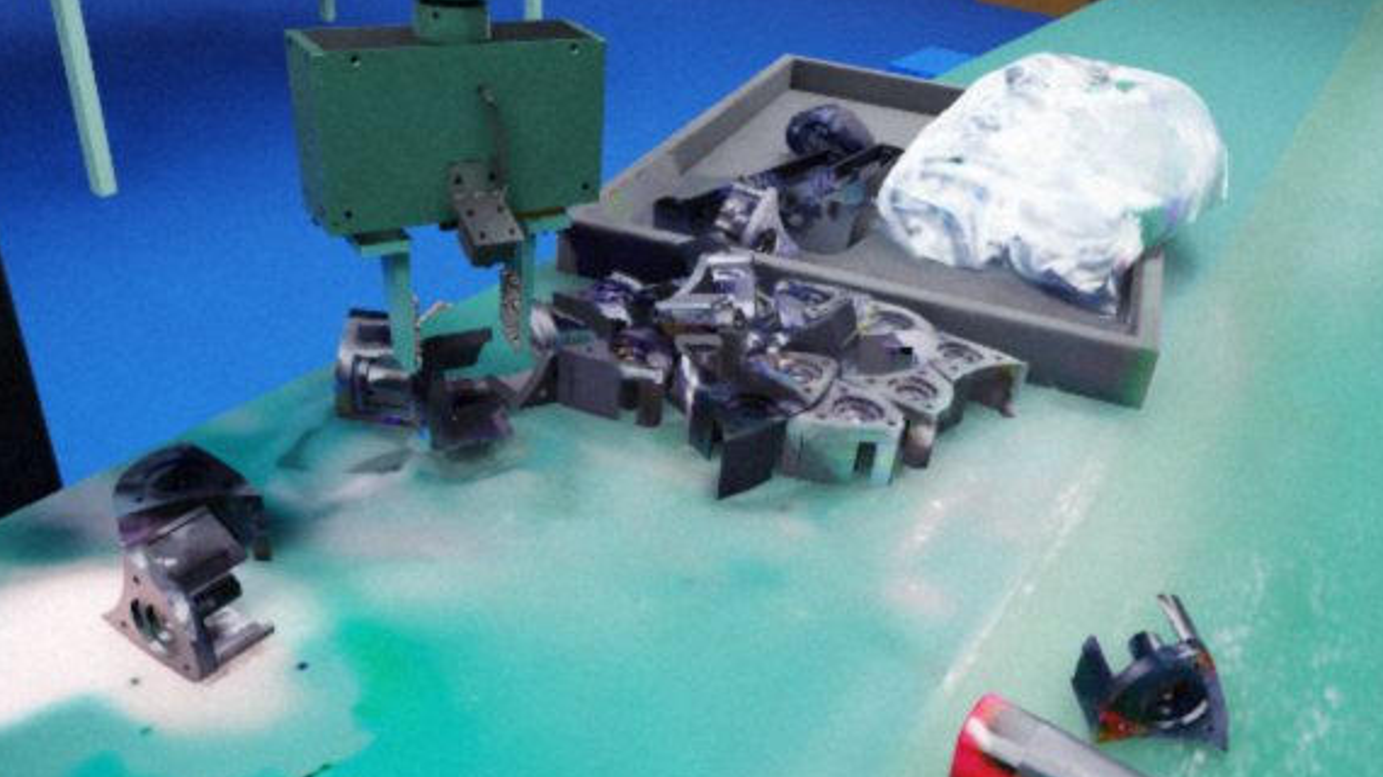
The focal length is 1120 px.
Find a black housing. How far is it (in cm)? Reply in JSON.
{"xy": [430, 399], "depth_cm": 64.4}
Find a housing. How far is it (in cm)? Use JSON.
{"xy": [588, 377], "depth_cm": 69.9}
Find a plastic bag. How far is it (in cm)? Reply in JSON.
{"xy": [1071, 222], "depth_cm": 90.8}
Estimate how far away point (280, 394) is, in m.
0.70
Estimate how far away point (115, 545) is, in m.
0.56
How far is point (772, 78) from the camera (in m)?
1.30
